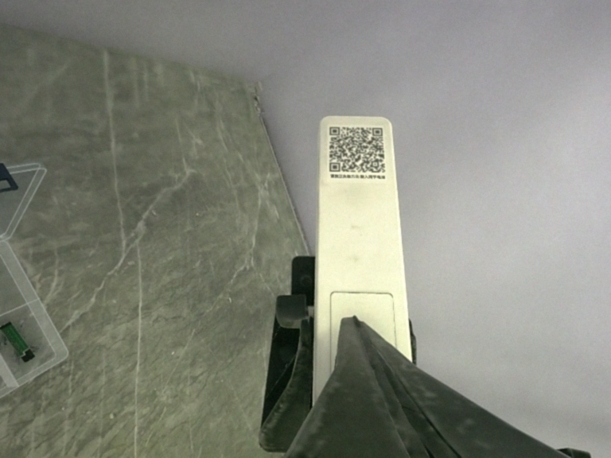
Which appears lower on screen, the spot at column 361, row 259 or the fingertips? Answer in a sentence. The fingertips are lower in the image.
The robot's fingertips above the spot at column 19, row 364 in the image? Yes.
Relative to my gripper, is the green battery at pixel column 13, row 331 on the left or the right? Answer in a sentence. Horizontally, the green battery at pixel column 13, row 331 is offset from the gripper to the left.
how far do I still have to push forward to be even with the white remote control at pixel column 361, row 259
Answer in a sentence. In the pointing direction, the distance still to close between the jaws and the white remote control at pixel column 361, row 259 is 3.6 cm.
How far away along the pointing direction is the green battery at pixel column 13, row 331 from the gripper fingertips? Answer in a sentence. The along-axis distance from the fingertips to the green battery at pixel column 13, row 331 works out to 12.7 cm.
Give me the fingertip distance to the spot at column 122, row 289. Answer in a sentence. The gap between the jaw tips and the spot at column 122, row 289 is about 42.8 cm.
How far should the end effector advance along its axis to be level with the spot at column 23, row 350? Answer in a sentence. For the fingertips to be even with the spot at column 23, row 350, the arm must advance 11.6 cm.
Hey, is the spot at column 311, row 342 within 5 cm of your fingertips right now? Yes.
